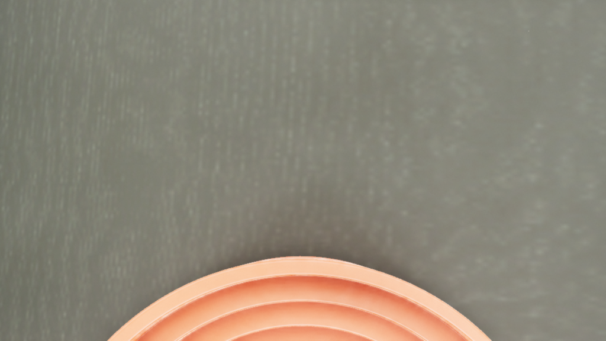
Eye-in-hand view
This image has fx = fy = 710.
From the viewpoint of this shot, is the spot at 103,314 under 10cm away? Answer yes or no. No
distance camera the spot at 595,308 The depth is 17.4cm.
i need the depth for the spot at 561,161 About 17.9cm.
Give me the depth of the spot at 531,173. Estimated at 17.8cm.
